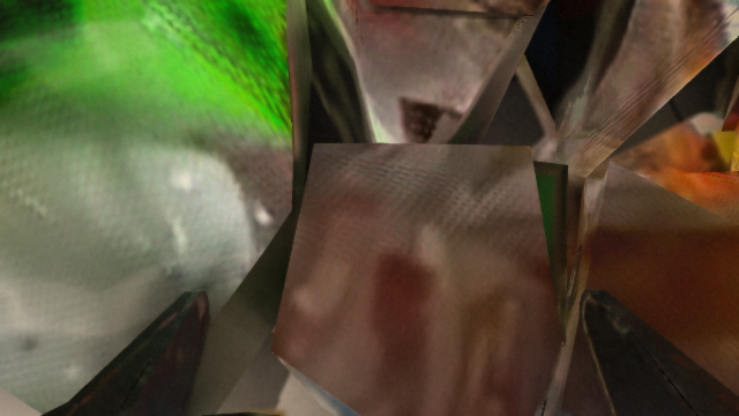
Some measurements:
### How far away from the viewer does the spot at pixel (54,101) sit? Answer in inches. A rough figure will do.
4 in from the camera.

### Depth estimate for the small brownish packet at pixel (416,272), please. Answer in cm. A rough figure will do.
That's 10 cm.

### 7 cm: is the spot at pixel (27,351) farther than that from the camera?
yes

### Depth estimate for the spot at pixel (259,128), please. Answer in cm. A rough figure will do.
Roughly 10 cm from the viewpoint.

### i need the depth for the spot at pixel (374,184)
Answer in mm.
I'd estimate 110 mm.

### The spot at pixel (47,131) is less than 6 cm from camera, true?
no

